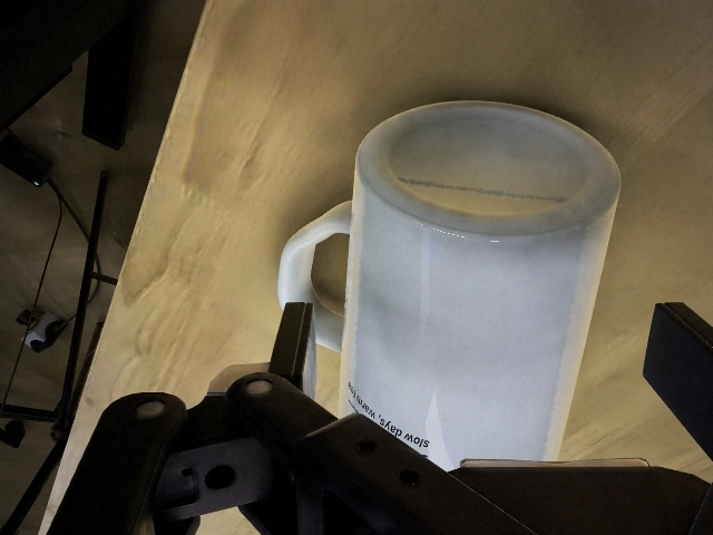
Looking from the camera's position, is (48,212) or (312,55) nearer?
(312,55)

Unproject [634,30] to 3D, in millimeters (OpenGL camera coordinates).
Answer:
(74, 63, -168)

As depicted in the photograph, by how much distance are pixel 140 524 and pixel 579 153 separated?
137 mm

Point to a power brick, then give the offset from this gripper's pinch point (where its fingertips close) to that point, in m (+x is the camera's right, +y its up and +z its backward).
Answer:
(40, 167), offset (-0.640, 0.205, -1.035)

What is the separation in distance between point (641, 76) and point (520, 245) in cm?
7.4

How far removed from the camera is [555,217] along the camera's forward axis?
0.143 meters

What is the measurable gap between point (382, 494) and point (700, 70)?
0.497 ft

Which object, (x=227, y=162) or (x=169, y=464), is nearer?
(x=169, y=464)

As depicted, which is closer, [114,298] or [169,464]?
[169,464]

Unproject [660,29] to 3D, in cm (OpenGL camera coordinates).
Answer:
(8.0, 6.3, -16.6)

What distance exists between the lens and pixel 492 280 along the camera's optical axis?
0.481 ft

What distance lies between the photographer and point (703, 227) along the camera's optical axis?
20.4cm

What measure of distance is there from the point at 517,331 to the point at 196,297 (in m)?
0.179

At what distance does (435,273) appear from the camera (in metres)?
0.150

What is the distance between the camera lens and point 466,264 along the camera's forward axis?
0.145 meters

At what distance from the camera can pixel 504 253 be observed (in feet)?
0.466

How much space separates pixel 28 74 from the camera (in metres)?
0.700

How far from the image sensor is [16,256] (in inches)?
57.99
